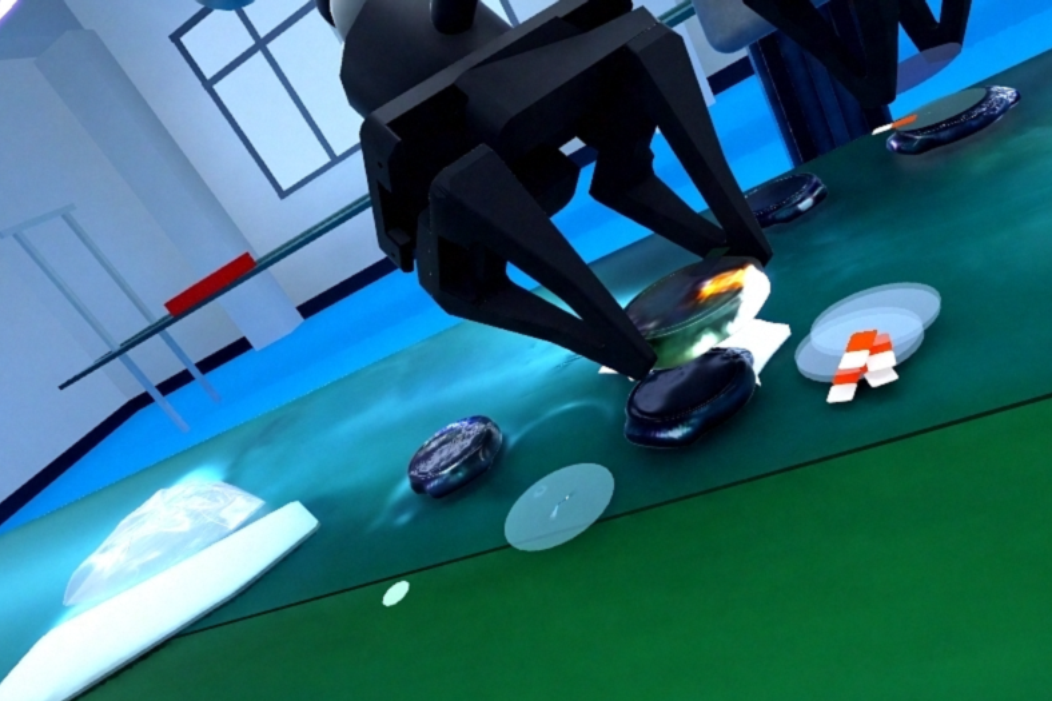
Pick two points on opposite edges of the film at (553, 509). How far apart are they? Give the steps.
Real size ≈ 4.4 cm
Opposite edges: (507, 541), (610, 472)
Size in the image = √((610 - 507)² + (541 - 472)²) = 124 px
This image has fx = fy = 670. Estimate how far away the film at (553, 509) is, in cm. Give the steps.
Depth = focal length × real size / size in the image = 670 × 4.4 / 124 = 23.8 cm
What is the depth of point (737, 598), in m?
0.170
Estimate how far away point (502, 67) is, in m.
0.199
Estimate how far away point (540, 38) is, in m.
0.205
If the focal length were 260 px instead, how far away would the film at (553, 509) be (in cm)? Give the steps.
Depth = focal length × real size / size in the image = 260 × 4.4 / 124 = 9.2 cm
